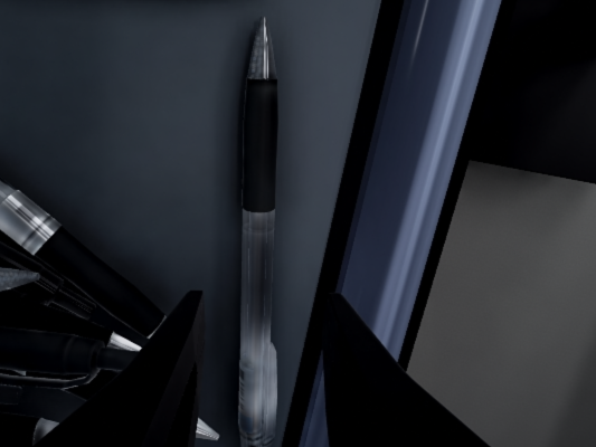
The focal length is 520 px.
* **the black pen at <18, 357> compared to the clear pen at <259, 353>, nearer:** the black pen
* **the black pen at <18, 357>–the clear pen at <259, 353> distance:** 6.4 cm
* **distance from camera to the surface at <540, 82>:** 94.9 cm
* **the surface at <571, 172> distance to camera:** 101.5 cm
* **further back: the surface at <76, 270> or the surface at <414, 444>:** the surface at <76, 270>
